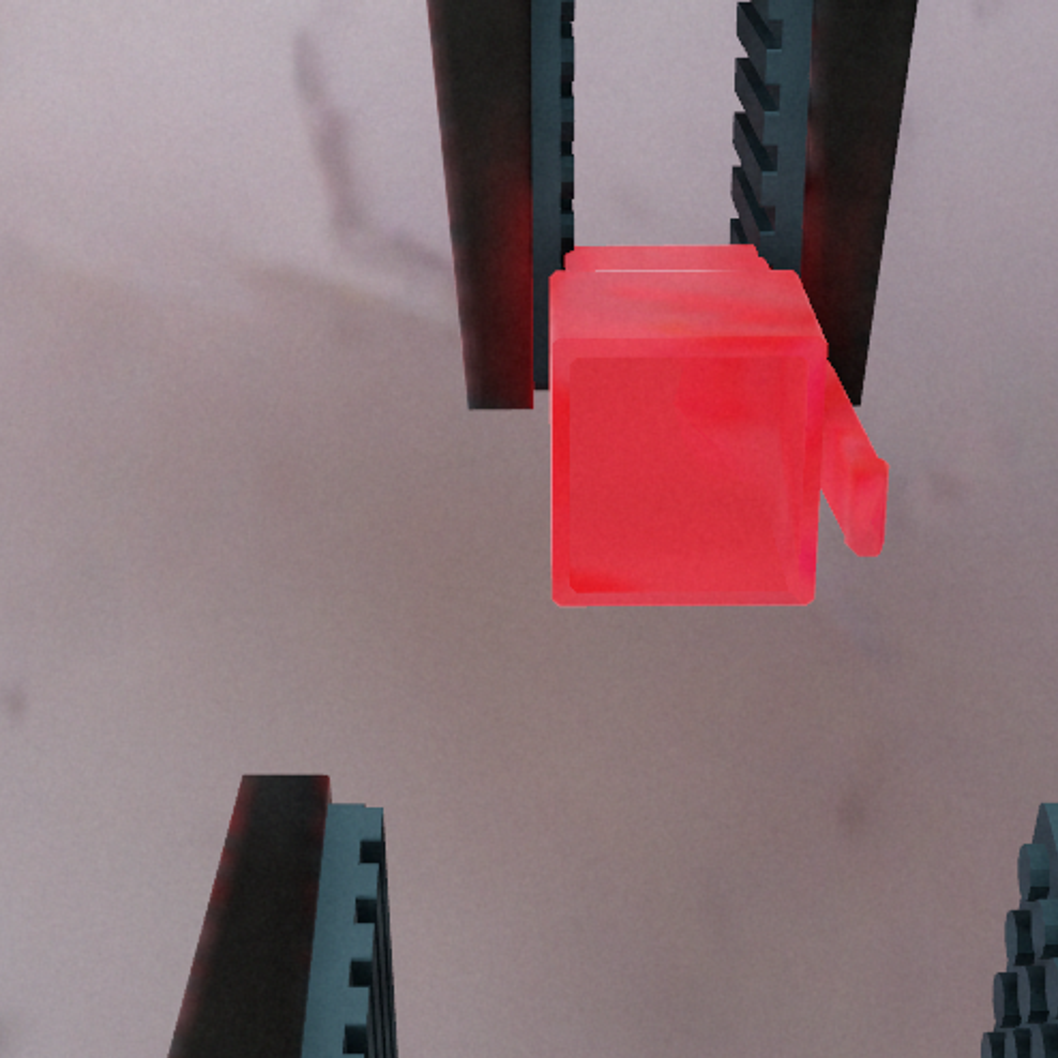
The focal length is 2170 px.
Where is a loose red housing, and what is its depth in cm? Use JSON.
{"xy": [660, 487], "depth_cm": 15.1}
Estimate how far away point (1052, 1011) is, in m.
0.112
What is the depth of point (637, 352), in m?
0.132
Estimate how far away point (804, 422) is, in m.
0.135
